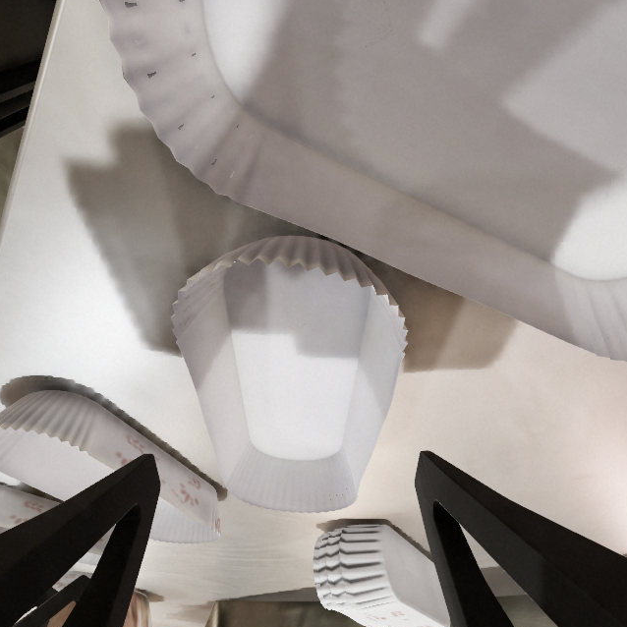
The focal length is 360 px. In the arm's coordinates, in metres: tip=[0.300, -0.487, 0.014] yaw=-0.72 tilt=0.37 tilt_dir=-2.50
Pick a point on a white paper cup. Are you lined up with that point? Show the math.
White paper cup: pixel (272, 378)
Going straight down, the gripper lands at: (297, 362)
Gap right in the image ≈ -0.011 m
Gap up in the image ≈ -0.011 m
Image right, in the arm's axes = (cos(yaw), sin(yaw)) = (cos(-0.72), sin(-0.72)) = (0.752, -0.659)
Image up, in the arm's axes = (-sin(yaw), cos(yaw)) = (0.659, 0.752)
Move = gap right × image right + gap up × image up = -0.011 × (0.752, -0.659) + (-0.011) × (0.659, 0.752) = (-0.016, -0.001) m
Goal = tip + move = (0.300, -0.487) + (-0.016, -0.001) = (0.284, -0.488) m
Length of the move = √((-0.016)² + (-0.001)²) = 0.016 m
Lined up (within 0.02 m)? 0.016 < 0.02, so yes
